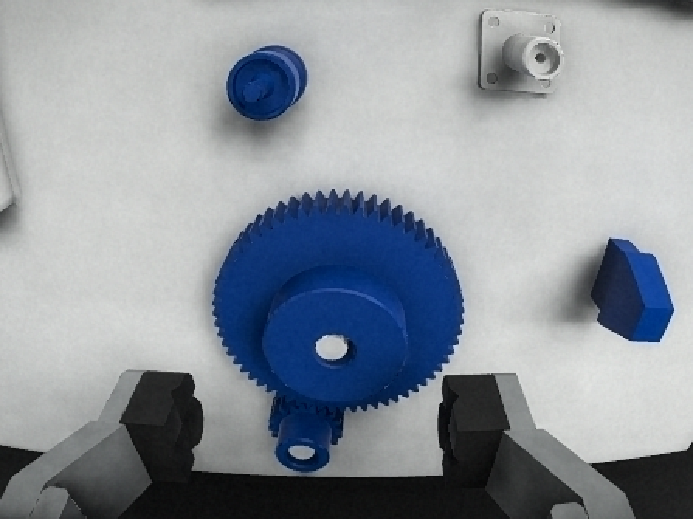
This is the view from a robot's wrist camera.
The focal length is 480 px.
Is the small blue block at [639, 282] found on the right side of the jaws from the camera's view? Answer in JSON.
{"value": true}

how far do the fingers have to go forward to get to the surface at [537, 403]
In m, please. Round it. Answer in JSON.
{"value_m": 0.03}

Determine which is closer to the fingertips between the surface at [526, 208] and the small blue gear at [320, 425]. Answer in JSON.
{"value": "small blue gear at [320, 425]"}

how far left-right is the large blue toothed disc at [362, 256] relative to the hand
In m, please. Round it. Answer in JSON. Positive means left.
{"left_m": -0.01}

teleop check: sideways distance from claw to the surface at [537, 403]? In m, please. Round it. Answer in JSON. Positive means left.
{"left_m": -0.07}

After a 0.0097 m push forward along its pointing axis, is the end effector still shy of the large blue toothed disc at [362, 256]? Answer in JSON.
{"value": true}

